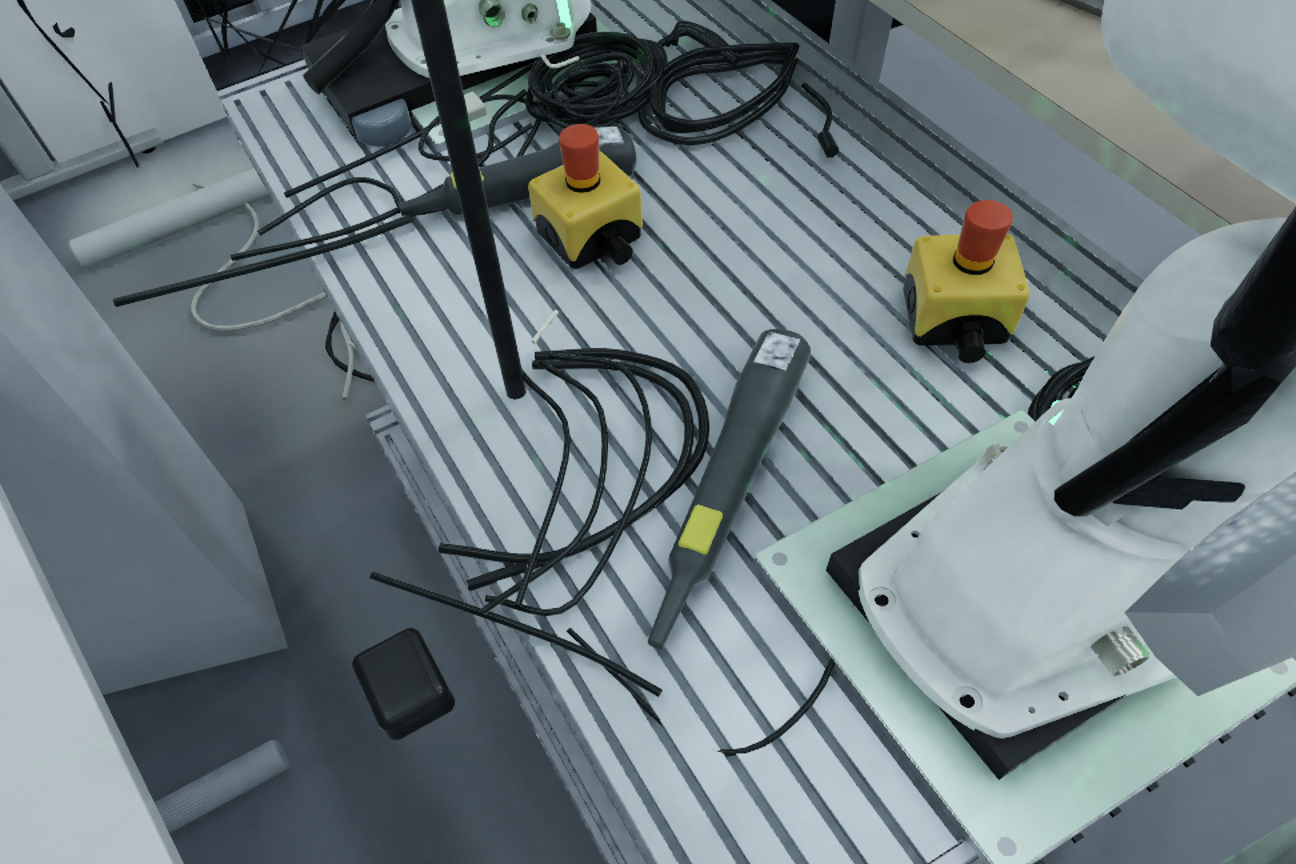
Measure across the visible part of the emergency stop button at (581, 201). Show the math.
Real span ≈ 10.5 cm
Edges: (556, 168), (627, 261)
Span in the image = √((627 − 556)² + (261 − 168)²) = 117 px
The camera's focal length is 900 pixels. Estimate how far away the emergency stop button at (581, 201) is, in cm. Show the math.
Distance from the camera = focal length × real span ÷ span in the image = 900 × 10.5 ÷ 117 = 80.8 cm
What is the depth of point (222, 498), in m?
1.456
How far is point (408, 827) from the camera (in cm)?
130.5
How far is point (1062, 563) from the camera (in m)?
0.493
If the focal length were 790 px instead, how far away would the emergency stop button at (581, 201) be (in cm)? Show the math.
Distance from the camera = focal length × real span ÷ span in the image = 790 × 10.5 ÷ 117 = 70.9 cm
